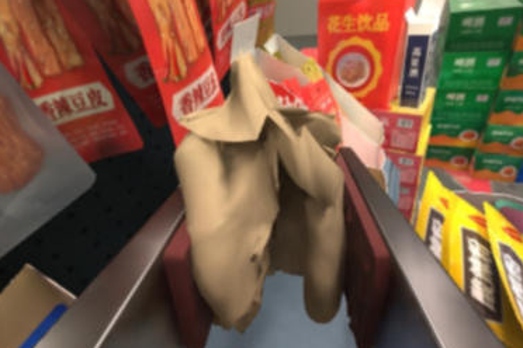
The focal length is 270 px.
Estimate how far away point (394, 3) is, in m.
0.64
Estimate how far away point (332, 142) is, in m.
0.13
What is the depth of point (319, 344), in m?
0.28
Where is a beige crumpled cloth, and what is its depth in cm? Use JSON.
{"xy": [255, 205], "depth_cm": 4.4}
